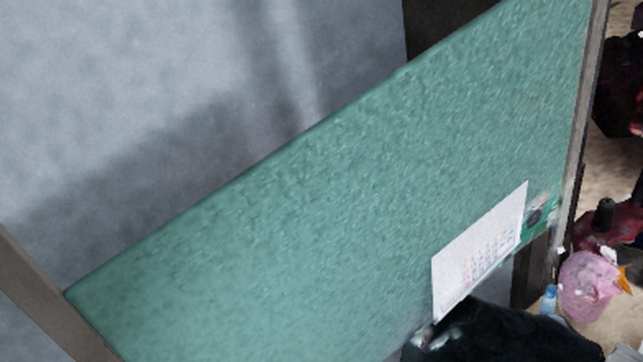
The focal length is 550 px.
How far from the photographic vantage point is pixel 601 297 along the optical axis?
1.326 metres

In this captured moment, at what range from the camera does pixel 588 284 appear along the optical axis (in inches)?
51.79

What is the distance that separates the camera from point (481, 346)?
51.44 inches

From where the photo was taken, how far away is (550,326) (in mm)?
1352

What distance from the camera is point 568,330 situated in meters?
1.355
